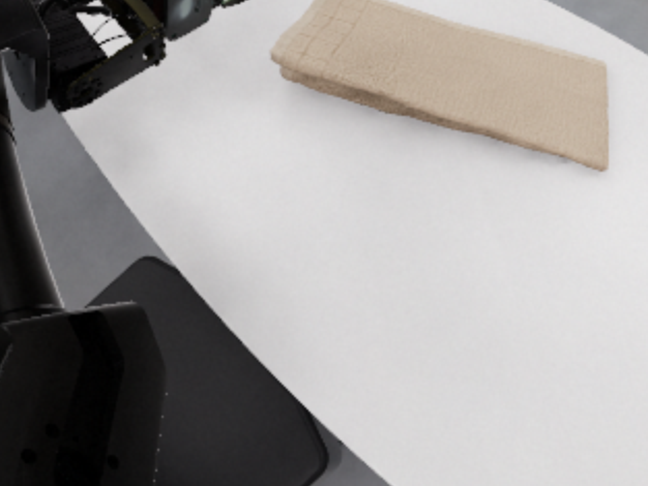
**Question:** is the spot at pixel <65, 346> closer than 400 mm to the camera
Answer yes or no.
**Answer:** yes

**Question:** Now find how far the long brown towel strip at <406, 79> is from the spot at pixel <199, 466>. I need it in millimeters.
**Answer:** about 763 mm

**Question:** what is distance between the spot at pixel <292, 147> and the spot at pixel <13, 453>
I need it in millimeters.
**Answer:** about 431 mm

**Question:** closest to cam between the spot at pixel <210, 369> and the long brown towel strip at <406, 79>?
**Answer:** the long brown towel strip at <406, 79>

